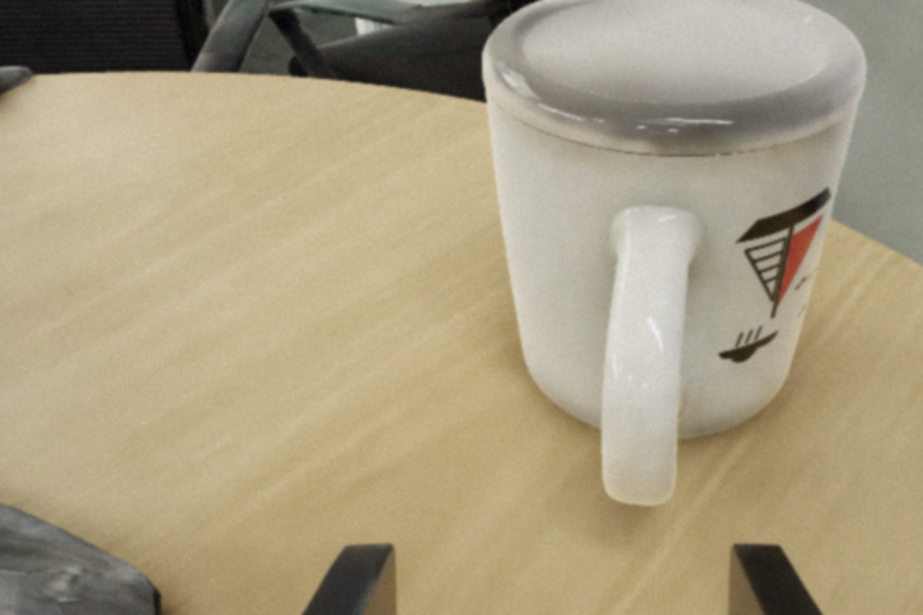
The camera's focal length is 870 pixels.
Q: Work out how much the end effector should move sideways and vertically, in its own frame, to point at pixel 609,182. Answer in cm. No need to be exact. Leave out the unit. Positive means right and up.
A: (1, 6)
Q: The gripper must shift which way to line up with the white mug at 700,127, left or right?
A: right
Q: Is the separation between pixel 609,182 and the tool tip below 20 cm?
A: Yes.
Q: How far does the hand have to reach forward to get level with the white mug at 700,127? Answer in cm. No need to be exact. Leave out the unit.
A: 7
